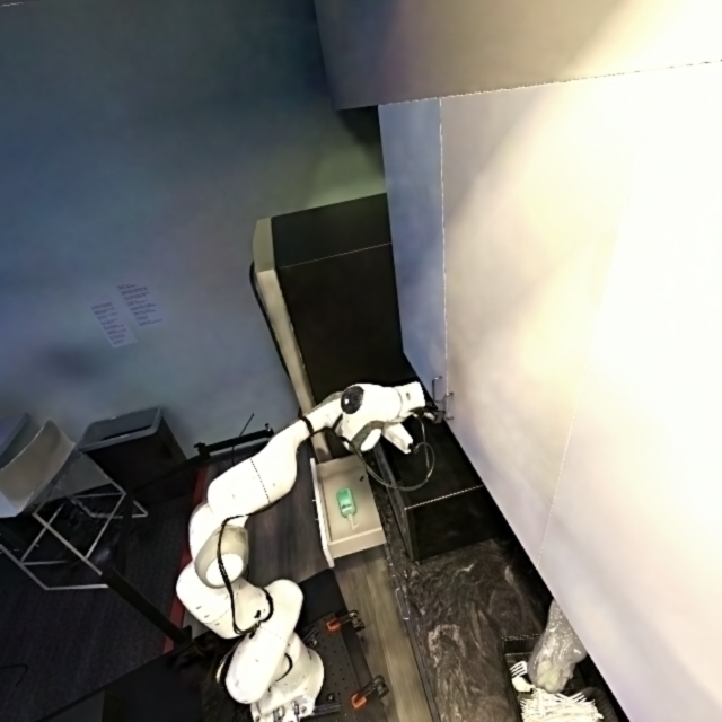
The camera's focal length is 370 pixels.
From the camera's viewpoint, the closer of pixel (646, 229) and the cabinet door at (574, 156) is pixel (646, 229).
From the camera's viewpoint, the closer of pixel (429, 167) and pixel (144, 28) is pixel (429, 167).
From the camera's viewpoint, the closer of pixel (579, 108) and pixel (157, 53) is pixel (579, 108).
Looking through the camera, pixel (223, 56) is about 65.8 inches away.
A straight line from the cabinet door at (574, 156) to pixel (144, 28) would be 78.8 inches long.
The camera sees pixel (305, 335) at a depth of 58.2 inches.
